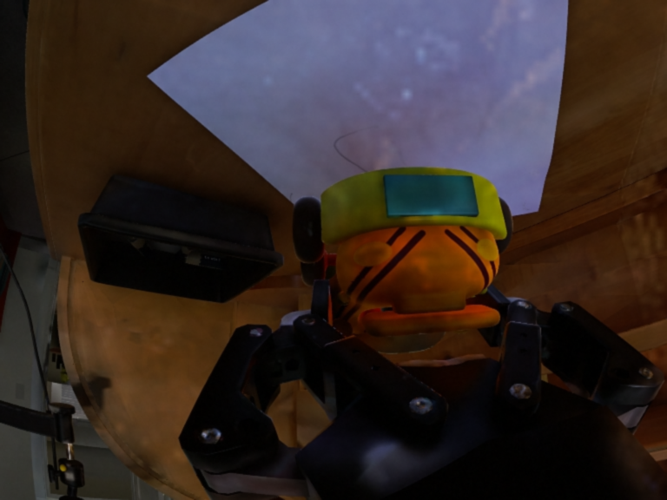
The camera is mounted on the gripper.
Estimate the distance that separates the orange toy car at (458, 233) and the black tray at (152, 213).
My estimate is 8.6 inches.
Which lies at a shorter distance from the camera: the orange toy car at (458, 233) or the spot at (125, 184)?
The orange toy car at (458, 233) sits closer.
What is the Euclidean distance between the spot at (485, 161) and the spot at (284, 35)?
Roughly 6.7 inches.
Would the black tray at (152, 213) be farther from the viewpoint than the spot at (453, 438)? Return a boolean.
True
